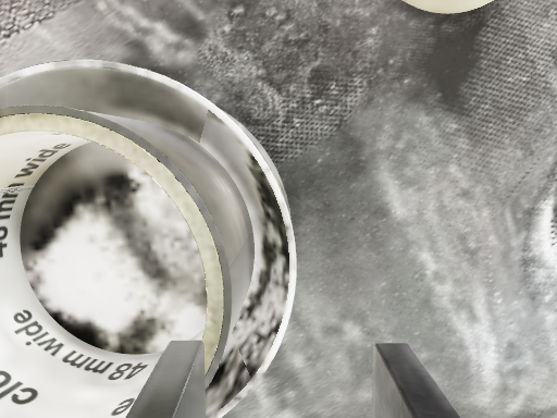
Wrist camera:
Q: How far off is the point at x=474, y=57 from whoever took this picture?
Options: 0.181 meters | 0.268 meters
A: 0.181 meters
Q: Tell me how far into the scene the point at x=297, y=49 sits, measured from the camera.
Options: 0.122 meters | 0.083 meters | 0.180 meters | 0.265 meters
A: 0.180 meters
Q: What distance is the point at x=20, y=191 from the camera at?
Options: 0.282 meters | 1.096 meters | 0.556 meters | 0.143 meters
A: 0.143 meters
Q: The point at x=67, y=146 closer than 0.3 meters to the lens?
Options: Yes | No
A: Yes
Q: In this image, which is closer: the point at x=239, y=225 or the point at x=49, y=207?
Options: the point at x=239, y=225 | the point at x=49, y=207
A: the point at x=239, y=225
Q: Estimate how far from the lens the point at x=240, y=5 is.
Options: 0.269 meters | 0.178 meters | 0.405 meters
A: 0.178 meters
